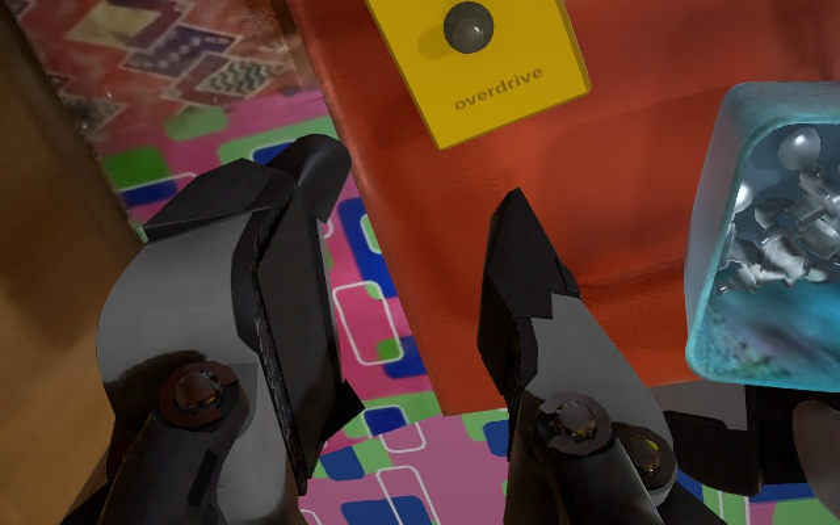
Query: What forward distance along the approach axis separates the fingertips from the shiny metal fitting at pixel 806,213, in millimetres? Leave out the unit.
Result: 98
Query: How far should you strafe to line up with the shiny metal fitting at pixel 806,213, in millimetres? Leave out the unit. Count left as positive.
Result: -147
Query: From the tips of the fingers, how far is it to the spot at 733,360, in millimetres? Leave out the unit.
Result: 184
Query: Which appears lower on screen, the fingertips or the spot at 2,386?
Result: the spot at 2,386
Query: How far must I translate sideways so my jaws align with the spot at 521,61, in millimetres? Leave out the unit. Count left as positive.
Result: -34
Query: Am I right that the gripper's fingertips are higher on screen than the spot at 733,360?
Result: yes
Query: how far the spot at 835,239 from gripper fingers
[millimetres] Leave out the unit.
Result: 209
